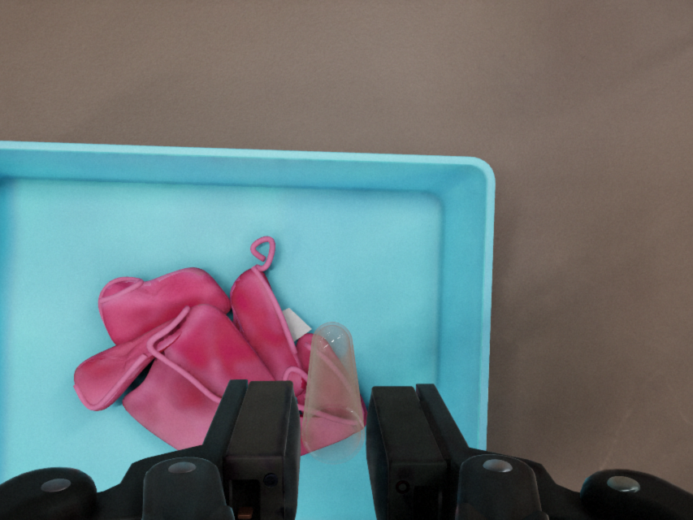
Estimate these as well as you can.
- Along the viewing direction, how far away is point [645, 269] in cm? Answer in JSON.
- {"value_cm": 47}
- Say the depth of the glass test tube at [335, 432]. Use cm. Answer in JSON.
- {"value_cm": 18}
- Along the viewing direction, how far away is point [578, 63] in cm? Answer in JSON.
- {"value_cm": 46}
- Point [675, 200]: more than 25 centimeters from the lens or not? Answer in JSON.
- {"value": true}
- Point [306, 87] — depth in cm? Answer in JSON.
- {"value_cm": 46}
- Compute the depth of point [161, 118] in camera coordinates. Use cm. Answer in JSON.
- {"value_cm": 45}
